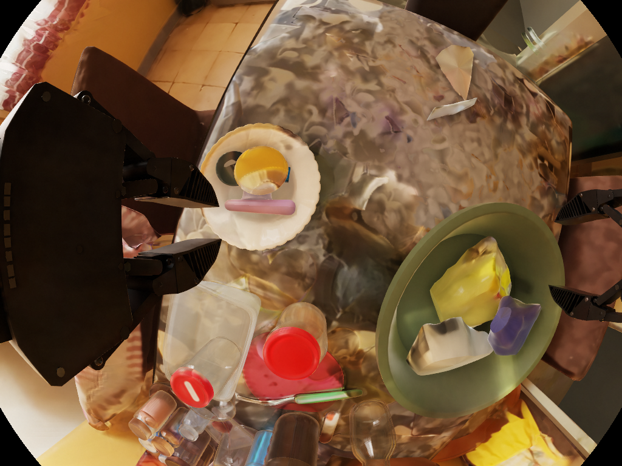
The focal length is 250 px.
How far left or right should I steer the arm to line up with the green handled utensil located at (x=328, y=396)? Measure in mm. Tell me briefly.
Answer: I'd say 97 mm right.
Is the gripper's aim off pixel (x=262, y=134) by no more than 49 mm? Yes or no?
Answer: No
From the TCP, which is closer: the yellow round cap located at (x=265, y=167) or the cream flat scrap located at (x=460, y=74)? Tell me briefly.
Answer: It's the yellow round cap that's closer.
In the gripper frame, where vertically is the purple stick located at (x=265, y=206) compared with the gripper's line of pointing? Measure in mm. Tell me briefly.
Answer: Approximately 17 mm up.
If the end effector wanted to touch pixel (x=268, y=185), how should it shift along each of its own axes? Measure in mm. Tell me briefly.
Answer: Head 23 mm right, 41 mm up and 105 mm forward.
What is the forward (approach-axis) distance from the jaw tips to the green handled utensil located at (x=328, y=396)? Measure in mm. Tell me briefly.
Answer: It's 140 mm.
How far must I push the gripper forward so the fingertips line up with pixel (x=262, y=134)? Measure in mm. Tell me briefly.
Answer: I'd say 111 mm.
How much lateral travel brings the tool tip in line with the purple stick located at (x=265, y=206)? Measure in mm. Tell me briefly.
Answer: Something like 18 mm right.
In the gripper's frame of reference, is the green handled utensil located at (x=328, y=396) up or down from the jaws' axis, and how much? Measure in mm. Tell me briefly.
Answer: It's 271 mm down.
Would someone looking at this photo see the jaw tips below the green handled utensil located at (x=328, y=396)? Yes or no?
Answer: No.
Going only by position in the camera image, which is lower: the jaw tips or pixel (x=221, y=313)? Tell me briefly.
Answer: In the camera image, pixel (x=221, y=313) appears lower than the jaw tips.
